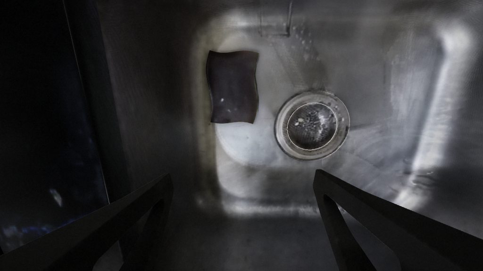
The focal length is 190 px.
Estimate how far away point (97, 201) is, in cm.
13.0
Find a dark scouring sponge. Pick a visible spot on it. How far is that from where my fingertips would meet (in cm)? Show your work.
Where the fingertips would meet: pixel (243, 179), depth ≈ 11.7 cm
Dark scouring sponge: pixel (229, 99), depth ≈ 28.9 cm
Ahead = object depth − fingertip depth = 28.9 − 11.7 = 17.2 cm
Right of the fingertips ≈ -2.0 cm
Down from the fingertips ≈ -8.1 cm
Straight-line distance = √(ahead² + right² + down²) = √(17.2² + (-2.0)² + (-8.1)²) = 19.1 cm
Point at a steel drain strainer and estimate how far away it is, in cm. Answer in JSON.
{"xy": [299, 120], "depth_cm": 32.7}
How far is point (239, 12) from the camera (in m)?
0.251
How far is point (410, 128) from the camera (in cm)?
30.1
